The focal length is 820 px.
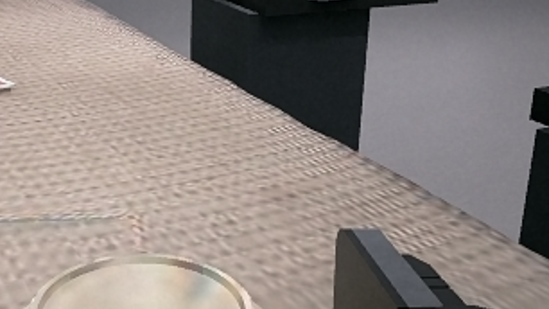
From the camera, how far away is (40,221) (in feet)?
1.12

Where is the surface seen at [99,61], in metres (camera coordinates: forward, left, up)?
(0.595, 0.129, 0.069)

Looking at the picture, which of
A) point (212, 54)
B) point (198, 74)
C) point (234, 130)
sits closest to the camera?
point (234, 130)

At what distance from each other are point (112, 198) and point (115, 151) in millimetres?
60

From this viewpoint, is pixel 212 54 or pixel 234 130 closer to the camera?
pixel 234 130

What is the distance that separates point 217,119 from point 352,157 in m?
0.09

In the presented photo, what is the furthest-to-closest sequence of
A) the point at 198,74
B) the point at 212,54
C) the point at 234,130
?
the point at 212,54, the point at 198,74, the point at 234,130

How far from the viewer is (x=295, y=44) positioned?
82.9cm

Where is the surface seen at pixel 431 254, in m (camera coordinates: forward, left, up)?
(0.340, -0.061, -0.039)

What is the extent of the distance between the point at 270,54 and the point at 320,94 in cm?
7.8

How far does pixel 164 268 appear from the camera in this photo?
193 millimetres

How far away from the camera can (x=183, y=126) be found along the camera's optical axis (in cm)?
46.8

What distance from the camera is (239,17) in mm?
811

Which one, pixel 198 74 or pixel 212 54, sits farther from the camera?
pixel 212 54

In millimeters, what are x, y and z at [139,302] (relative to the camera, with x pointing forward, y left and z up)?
(178, 30, -32)

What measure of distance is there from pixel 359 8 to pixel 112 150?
0.46m

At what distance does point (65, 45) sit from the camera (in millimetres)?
638

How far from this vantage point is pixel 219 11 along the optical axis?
0.85m

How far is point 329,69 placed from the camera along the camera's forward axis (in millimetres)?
860

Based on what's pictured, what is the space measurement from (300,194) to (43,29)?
0.39m

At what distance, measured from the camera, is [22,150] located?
420 millimetres

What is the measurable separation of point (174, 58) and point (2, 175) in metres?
0.25

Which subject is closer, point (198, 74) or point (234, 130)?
point (234, 130)
